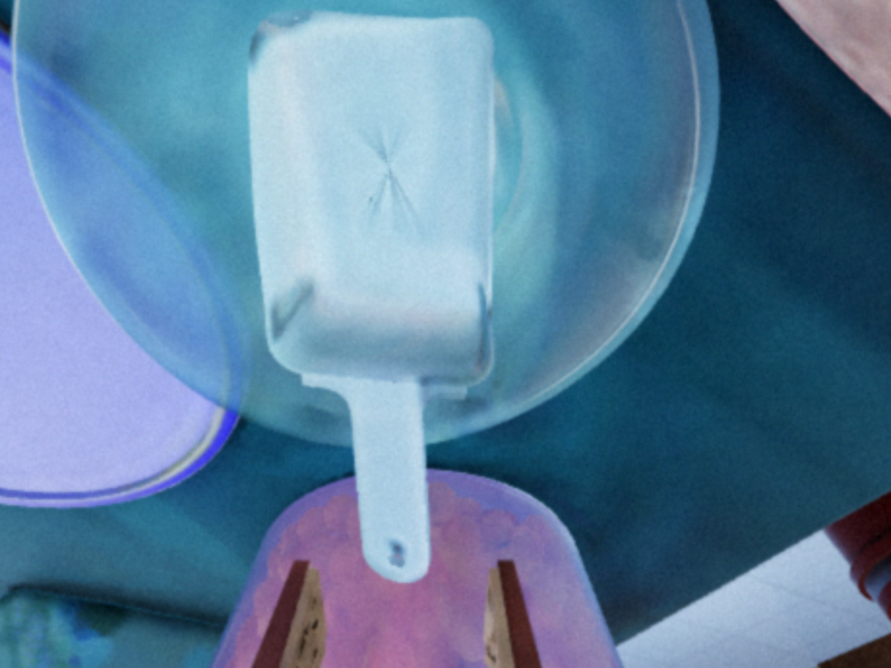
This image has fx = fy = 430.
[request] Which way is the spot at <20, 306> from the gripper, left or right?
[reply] Left
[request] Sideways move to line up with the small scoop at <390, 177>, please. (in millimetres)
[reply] Left: 5 millimetres
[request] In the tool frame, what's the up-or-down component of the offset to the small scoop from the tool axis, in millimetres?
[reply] Up: 89 millimetres
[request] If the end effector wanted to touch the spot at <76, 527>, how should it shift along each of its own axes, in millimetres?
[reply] Left: 178 millimetres, down: 87 millimetres and forward: 100 millimetres
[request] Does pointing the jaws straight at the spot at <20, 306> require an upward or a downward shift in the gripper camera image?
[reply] Up
